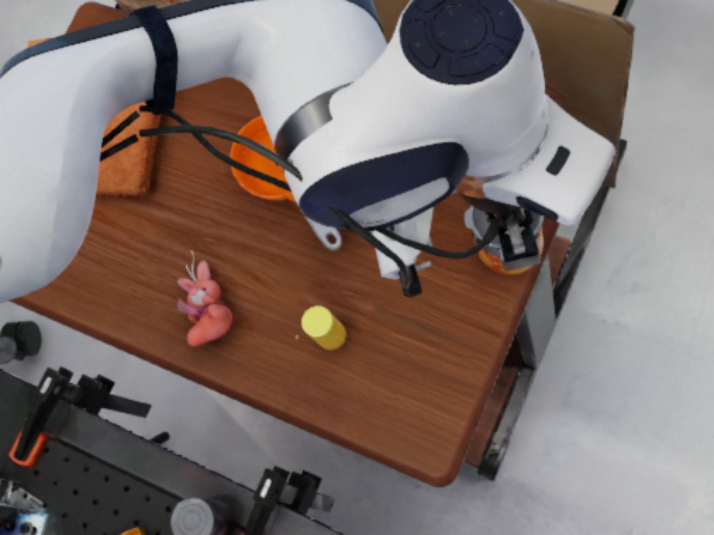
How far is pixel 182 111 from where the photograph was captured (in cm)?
111.0

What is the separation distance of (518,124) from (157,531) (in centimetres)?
60.0

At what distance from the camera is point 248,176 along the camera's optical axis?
1063 millimetres

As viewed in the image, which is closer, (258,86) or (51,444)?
(258,86)

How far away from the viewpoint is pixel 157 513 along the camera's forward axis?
3.370 feet

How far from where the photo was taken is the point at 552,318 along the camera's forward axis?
159.1 centimetres

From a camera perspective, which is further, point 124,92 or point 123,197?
point 123,197

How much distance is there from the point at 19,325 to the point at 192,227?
0.919 metres

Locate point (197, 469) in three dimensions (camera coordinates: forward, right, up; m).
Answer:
(1.042, -0.162, -0.205)

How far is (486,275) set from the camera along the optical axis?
0.988 metres

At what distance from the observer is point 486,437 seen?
1.632 m

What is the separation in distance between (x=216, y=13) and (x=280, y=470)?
505 mm

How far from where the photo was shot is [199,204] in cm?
107.4

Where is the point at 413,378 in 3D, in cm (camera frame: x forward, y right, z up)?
(97.5, 5.3, -10.5)

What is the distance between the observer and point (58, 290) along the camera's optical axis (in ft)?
3.547

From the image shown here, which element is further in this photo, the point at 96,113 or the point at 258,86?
the point at 258,86

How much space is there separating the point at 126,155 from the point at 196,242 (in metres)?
0.122

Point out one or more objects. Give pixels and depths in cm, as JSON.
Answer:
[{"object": "bar clamp", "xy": [272, 492], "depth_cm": 97.5}, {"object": "pink plush toy", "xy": [210, 320], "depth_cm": 99.8}]
